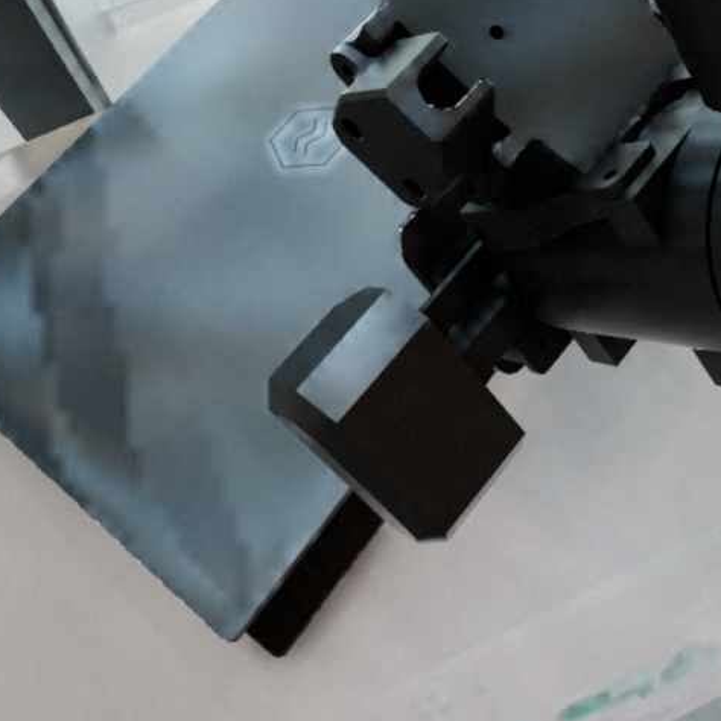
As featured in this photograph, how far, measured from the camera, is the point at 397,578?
33.6 cm

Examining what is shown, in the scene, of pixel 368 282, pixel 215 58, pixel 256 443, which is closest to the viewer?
pixel 256 443

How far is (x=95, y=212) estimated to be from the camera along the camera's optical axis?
37.9 cm

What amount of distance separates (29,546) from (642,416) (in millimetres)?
283

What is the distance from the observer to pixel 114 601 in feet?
1.128

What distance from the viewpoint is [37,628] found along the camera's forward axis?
1.124ft

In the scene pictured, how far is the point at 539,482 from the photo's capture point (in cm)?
34.5

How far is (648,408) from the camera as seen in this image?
35.2cm

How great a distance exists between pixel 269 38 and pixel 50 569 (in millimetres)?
282

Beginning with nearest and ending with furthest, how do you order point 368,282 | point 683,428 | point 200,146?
1. point 368,282
2. point 683,428
3. point 200,146

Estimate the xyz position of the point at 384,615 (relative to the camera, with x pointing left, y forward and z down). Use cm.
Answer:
(-1.0, 33.1, 10.7)

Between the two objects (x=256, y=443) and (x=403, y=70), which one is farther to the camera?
(x=256, y=443)

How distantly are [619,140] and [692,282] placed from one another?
0.034 metres

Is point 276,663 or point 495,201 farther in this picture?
point 276,663

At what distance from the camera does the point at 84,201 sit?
38.5 centimetres

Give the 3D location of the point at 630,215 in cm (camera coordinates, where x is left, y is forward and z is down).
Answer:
(-5.3, 15.3, -2.9)

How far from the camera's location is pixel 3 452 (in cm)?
37.5

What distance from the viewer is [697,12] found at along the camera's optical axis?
10.8 centimetres

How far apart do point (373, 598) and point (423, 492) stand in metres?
0.159

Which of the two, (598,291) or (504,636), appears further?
(504,636)

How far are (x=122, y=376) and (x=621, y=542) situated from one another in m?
0.221

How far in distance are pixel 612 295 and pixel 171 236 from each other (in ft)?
0.774

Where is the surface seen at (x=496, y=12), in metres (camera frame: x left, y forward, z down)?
(-0.028, 0.161, -0.072)
